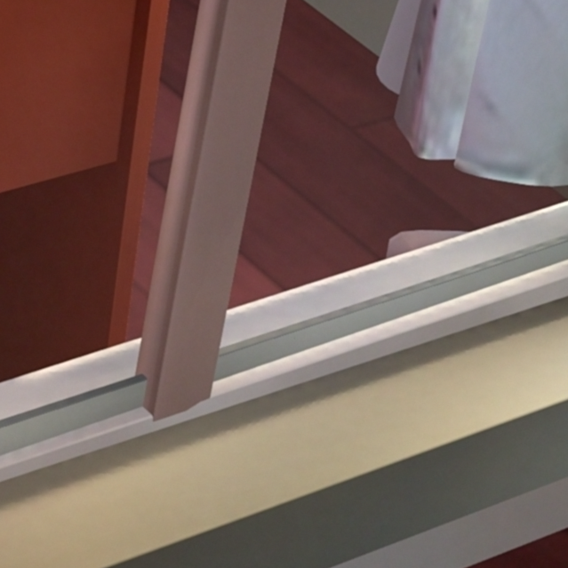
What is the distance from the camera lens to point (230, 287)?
2482 mm

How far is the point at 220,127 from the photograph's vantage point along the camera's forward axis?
237.2cm

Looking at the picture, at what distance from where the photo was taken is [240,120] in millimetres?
2381

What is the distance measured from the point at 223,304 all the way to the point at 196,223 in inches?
3.80

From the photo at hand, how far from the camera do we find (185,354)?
2.493m

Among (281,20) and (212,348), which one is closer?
(281,20)

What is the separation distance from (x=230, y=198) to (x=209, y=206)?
0.064 feet

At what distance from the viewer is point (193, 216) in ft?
7.901

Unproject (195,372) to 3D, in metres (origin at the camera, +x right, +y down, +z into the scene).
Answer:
(-0.068, 0.067, 2.513)

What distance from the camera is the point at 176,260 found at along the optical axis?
7.983ft

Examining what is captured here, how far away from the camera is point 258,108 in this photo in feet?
7.830

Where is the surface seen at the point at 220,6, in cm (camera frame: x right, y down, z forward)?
(-4.4, -19.4, 231.0)

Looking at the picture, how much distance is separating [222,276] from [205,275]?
19mm

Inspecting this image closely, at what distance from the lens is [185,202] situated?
2405 millimetres

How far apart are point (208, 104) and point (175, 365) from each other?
9.39 inches

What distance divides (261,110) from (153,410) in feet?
0.867

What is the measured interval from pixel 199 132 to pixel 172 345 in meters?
0.190

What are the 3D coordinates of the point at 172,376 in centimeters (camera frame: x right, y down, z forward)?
(-8.4, 7.0, 249.8)

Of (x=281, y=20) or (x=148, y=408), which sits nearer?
(x=281, y=20)

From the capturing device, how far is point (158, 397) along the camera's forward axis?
2.502 m
